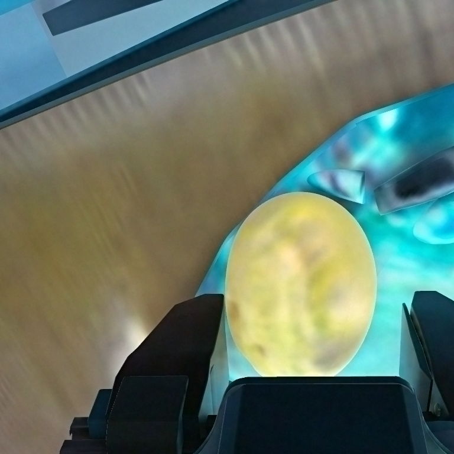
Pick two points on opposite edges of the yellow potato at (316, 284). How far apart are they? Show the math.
Physical size ~ 3.7 cm
Edge pixels: (225, 284), (376, 284)
Size in the image = 376 - 225 = 151 px
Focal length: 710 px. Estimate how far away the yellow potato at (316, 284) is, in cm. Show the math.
Distance = focal length * physical size / size in the image = 710 * 3.7 / 151 = 17.4 cm
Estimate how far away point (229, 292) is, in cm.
17.2
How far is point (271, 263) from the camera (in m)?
0.163
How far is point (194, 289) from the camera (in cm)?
21.4
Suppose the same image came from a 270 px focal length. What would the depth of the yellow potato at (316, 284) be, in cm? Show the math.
Distance = focal length * physical size / size in the image = 270 * 3.7 / 151 = 6.6 cm
